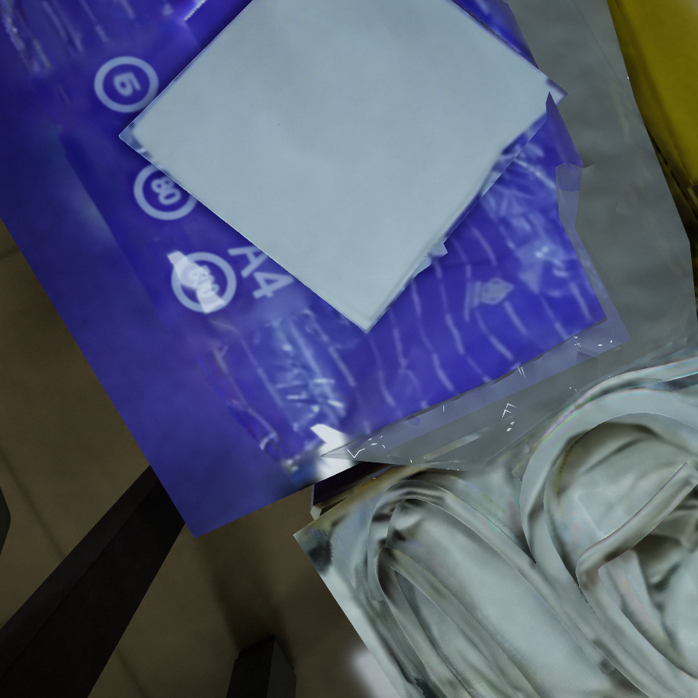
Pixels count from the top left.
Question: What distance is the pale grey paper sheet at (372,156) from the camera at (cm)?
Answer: 57.9 cm.

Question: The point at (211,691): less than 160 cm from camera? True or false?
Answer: True.

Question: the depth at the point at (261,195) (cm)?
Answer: 57.4 cm.

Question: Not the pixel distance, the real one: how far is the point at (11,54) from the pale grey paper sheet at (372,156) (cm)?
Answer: 24.1 cm.

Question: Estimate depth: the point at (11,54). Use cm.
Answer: 57.9 cm.

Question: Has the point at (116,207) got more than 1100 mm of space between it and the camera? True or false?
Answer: False.

